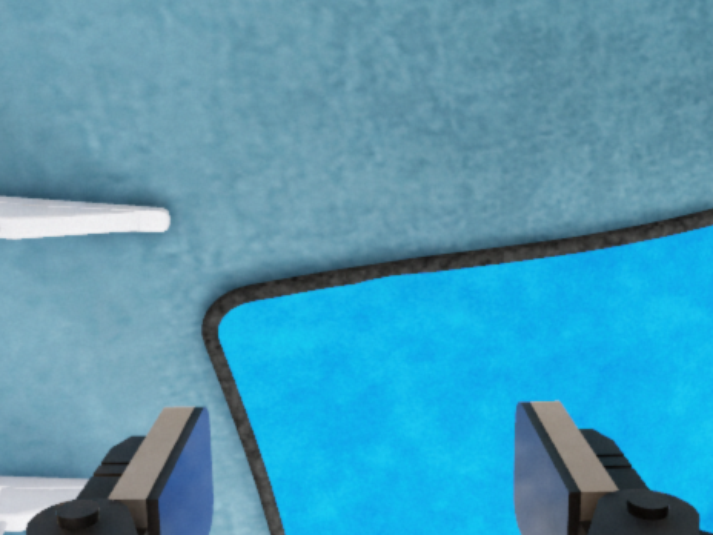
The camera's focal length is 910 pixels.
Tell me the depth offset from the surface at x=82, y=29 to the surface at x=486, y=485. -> The depth of the surface at x=486, y=485 minus the depth of the surface at x=82, y=29 comes out to 3.2 inches.
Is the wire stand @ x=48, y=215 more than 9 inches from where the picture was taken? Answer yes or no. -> Yes.
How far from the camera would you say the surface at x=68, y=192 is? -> Measured from the camera, the surface at x=68, y=192 is 16.4 inches away.
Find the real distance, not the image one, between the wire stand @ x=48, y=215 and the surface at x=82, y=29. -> Taking depth into account, the wire stand @ x=48, y=215 and the surface at x=82, y=29 are 3.2 inches apart.
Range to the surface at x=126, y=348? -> Looking through the camera, the surface at x=126, y=348 is about 17.4 inches away.
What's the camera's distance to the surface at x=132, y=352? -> The surface at x=132, y=352 sits 17.4 inches from the camera.
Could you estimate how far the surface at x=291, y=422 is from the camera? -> The surface at x=291, y=422 has a depth from the camera of 17.9 inches.
